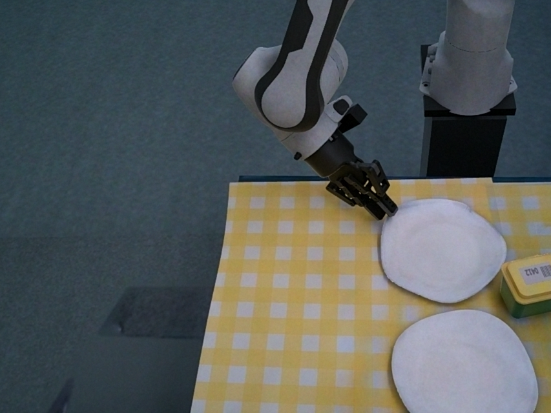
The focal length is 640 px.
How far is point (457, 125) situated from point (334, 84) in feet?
1.462

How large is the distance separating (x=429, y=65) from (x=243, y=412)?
2.646 feet

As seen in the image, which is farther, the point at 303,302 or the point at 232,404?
the point at 303,302

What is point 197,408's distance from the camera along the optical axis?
94.7cm

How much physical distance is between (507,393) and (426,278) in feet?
0.699

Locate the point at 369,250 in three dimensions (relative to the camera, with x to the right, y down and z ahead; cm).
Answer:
(15.9, 7.4, 108.7)

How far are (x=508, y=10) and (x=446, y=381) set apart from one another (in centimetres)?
62.9

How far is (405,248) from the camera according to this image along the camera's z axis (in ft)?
3.541

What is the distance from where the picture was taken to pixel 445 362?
95.0cm

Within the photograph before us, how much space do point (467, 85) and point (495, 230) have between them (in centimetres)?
30.0

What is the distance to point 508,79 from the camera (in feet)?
4.038

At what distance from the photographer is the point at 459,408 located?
908 mm

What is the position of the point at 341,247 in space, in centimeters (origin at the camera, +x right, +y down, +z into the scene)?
(11.3, 7.0, 109.6)

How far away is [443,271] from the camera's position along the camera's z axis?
41.19 inches

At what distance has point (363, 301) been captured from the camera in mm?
1030

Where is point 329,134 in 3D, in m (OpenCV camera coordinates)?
(0.085, -0.113, 1.006)

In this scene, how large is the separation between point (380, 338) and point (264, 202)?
0.334m

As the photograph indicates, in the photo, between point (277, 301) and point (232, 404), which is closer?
point (232, 404)

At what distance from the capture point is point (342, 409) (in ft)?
3.036

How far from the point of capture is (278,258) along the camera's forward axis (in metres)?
1.095

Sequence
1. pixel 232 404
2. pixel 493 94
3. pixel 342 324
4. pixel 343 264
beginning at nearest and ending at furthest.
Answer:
pixel 232 404 < pixel 342 324 < pixel 343 264 < pixel 493 94

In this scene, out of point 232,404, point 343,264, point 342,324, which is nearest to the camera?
point 232,404

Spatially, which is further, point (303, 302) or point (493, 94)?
point (493, 94)
